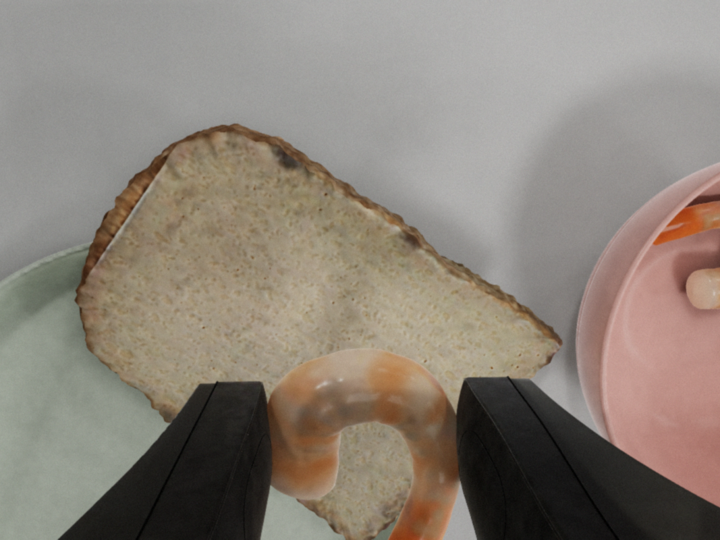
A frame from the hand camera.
- I'm checking: the shrimp at column 331, row 388 further than 0.2 metres from the camera?
- No
- Estimate the distance from the camera to the spot at column 149, row 231. Give it in metres. Roughly is fine.
- 0.17 metres from the camera.
- Estimate depth: the spot at column 73, row 401. Give it in metres. Roughly is fine.
- It's 0.21 metres away.
- The spot at column 20, row 537 and the spot at column 619, row 283: which is further from the camera?
- I think the spot at column 20, row 537.
- Distance of the spot at column 76, row 536 from camera < 0.03 metres?
- No
- The spot at column 263, row 528 vs the spot at column 319, row 385: is the first one nearer the camera?
- No
